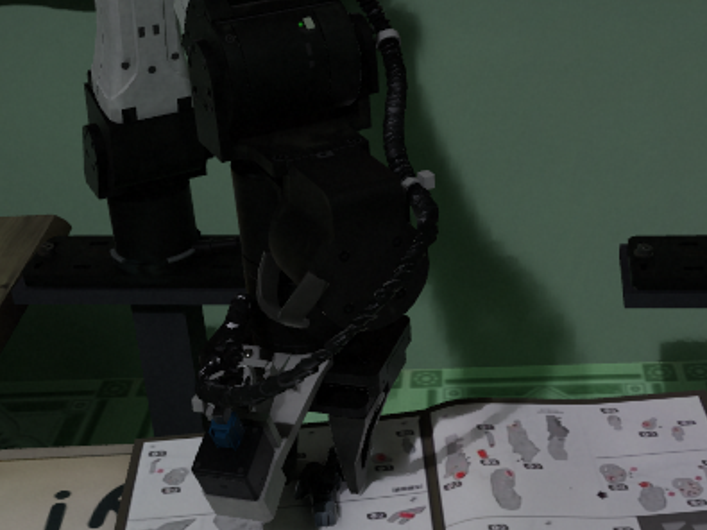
Input: Point (468, 453) is how far from the camera?
(A) 0.730 m (B) 4.214 m (C) 2.349 m (D) 1.309 m
Output: (A) 0.730 m
Input: Find the depth of point (215, 409).
(A) 0.399 m (B) 0.581 m
Output: (B) 0.581 m
Input: Range to point (469, 104)?
(A) 0.693 m (B) 1.224 m
Output: (B) 1.224 m
Input: farther from camera: point (54, 2) or point (99, 151)?
(A) point (54, 2) (B) point (99, 151)
Output: (A) point (54, 2)
